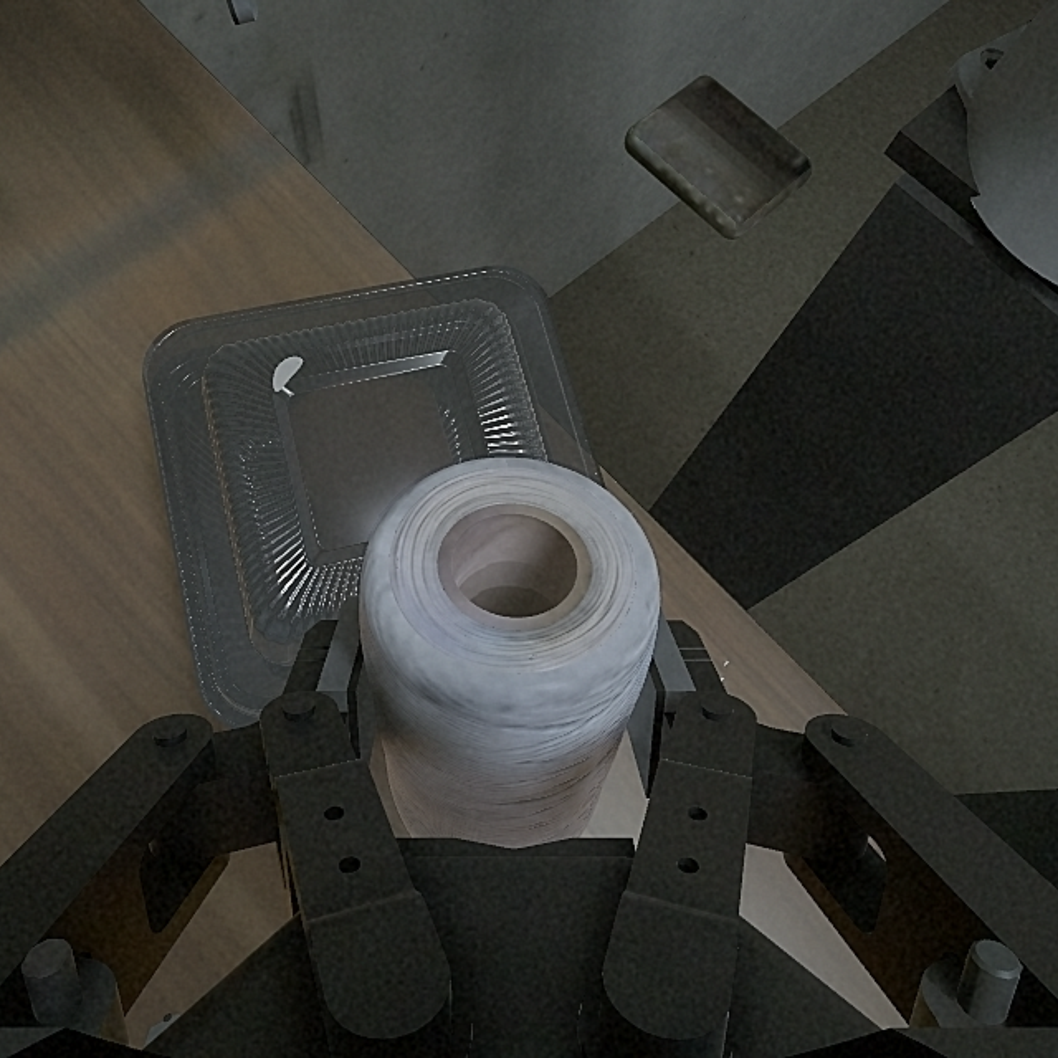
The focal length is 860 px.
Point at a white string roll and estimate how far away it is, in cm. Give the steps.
Pixel: (467, 693)
Edge pixels: (360, 650), (654, 650)
Span in pixels = 654 − 360 = 294 px
Actual span ≈ 4.5 cm
Distance from the camera = focal length × actual span / span in pixels = 860 × 4.5 / 294 = 13.2 cm
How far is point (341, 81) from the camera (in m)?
0.725
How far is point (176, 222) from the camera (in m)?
0.394
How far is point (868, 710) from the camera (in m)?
1.229
